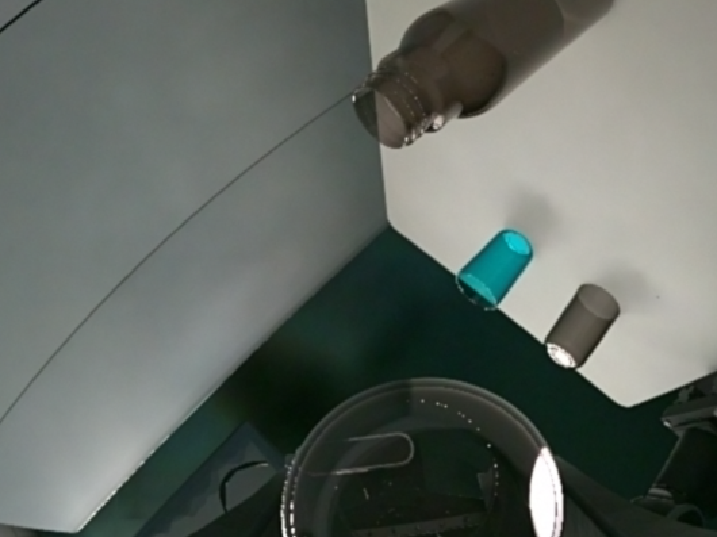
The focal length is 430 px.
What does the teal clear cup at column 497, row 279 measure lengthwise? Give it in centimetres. 11.8 centimetres
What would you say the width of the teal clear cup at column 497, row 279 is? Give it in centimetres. 6.4 centimetres
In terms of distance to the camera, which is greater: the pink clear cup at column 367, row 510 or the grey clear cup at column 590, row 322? the grey clear cup
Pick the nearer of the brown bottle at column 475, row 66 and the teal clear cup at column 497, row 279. the brown bottle
